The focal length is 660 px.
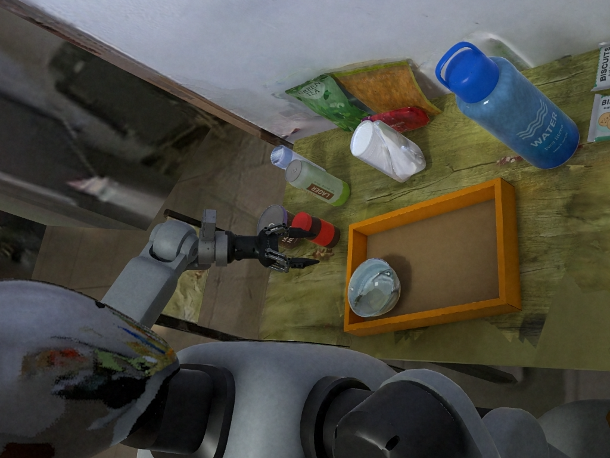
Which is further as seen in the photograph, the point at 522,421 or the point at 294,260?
the point at 294,260

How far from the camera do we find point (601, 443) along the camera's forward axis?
142.9cm

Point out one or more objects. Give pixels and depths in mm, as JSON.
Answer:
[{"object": "jar", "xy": [332, 237], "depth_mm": 1539}, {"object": "blue water bottle", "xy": [519, 109], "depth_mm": 1052}, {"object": "white roll", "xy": [391, 152], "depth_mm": 1384}, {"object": "green tea pouch", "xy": [348, 118], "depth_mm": 1569}, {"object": "pale blue bowl", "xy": [377, 277], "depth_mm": 1400}]

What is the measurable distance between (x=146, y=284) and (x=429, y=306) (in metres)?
0.56

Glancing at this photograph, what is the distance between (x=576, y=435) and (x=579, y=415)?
4.3 cm

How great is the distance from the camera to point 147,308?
124.6 cm

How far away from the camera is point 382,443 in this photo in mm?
537

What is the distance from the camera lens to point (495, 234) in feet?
4.07

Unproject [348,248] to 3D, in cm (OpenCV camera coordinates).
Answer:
(9.7, 4.3, 145.0)

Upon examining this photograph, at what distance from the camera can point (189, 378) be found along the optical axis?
0.65 metres

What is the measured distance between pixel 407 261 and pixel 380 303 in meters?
0.10

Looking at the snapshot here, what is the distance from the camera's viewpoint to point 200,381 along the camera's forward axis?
659mm

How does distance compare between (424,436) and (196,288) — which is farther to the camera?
(196,288)

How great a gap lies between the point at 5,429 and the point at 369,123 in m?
1.01

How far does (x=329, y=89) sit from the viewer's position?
147.7cm

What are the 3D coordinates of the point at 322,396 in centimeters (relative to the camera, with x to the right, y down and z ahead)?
(1.7, 16.1, 63.1)

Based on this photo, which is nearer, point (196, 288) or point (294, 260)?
point (294, 260)

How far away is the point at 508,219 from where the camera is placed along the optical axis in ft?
3.93
